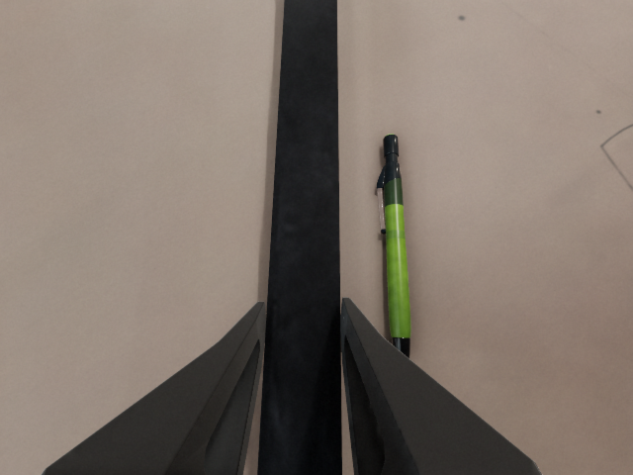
The long black ruler at <316, 425> sits 4.2 in from the camera.
Seen from the camera, the green mechanical pencil at <395, 268> lies at a depth of 6.2 in.
The depth of pixel <4, 93> is 8.3 in.
The segment joining pixel <560, 120> and the long black ruler at <316, 425> has a length of 9.8 in.
The depth of pixel <560, 120> minus the depth of pixel <286, 197> comes out to 2.5 in.
Along the camera's viewing axis, pixel <81, 296> is 6.6 in out.
From where the picture was taken, pixel <277, 388> is about 4.3 in away.
The distance between the lens and pixel <240, 210> is 7.1 in.
